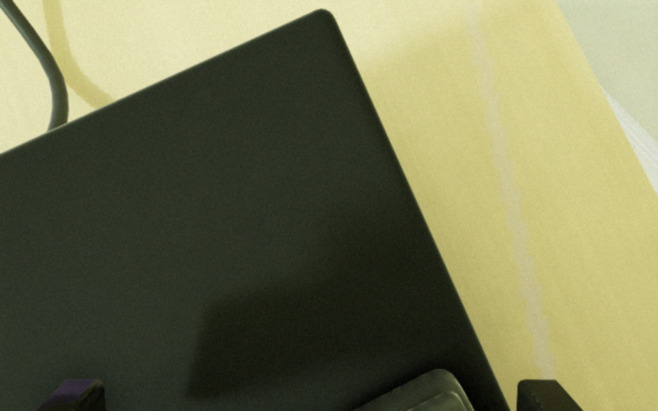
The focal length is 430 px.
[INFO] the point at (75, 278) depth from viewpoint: 4 inches
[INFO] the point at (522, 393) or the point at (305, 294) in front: The point at (522, 393)
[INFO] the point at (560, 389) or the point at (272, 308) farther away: The point at (272, 308)
